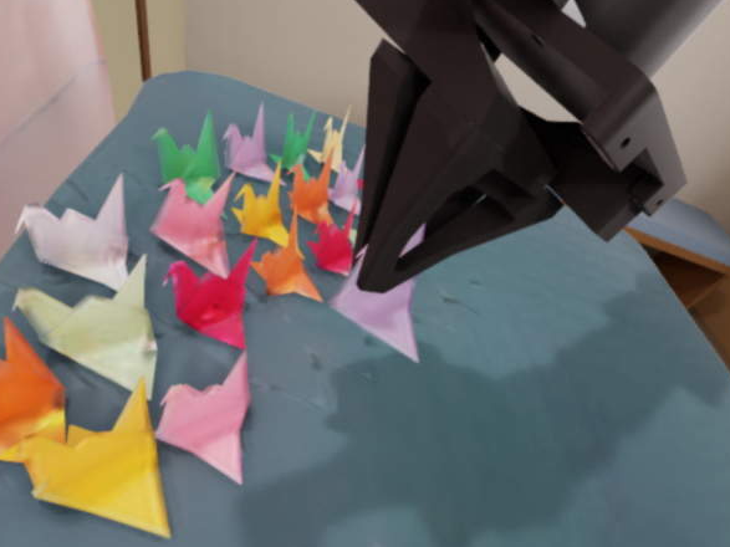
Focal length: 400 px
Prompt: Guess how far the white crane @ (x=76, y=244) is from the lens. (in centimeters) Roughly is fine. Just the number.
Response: 24

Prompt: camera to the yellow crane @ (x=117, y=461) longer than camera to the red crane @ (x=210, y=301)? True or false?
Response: false

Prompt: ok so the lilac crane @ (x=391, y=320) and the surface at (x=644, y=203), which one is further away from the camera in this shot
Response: lilac crane @ (x=391, y=320)

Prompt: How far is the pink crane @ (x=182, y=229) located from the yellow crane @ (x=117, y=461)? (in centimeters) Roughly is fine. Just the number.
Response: 14

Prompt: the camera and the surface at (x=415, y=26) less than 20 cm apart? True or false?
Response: true

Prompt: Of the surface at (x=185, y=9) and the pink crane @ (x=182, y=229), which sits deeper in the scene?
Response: surface at (x=185, y=9)

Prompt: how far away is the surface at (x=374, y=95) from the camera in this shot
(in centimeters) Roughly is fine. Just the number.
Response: 13

